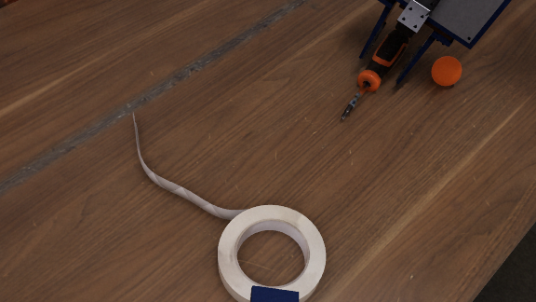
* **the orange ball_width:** 40 mm
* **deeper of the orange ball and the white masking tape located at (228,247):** the orange ball
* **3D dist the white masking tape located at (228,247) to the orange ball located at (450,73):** 399 mm
